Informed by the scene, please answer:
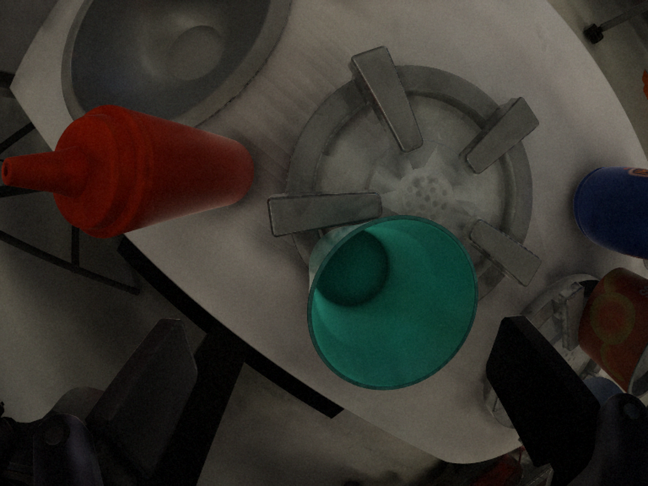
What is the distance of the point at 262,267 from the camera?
6.07 inches

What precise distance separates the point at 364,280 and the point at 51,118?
9.21 inches

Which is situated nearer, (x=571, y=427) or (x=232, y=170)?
(x=571, y=427)

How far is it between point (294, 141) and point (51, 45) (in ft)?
0.707

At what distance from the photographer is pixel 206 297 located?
15.8 centimetres

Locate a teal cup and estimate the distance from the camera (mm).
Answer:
(382,317), 119 mm

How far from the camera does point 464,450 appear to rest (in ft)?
0.617

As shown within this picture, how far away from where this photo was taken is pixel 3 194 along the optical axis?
317 mm

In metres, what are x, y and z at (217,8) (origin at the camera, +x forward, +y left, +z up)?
(0.168, 0.081, 0.179)

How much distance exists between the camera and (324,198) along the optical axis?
0.396 feet

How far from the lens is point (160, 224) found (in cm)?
15.0

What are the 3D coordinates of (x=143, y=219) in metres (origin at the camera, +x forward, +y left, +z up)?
(0.068, 0.047, 0.006)

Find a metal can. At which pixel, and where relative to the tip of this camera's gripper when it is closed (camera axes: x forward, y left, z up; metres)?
[613, 329], offset (0.018, -0.151, -0.022)

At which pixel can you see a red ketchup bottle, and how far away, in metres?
(186,153), 0.077 metres

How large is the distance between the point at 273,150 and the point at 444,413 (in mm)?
202

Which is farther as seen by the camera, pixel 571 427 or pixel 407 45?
pixel 407 45

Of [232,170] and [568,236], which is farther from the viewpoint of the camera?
[568,236]

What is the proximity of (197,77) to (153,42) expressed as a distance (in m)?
0.055

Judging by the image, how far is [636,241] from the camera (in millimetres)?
93

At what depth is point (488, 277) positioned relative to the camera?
142mm
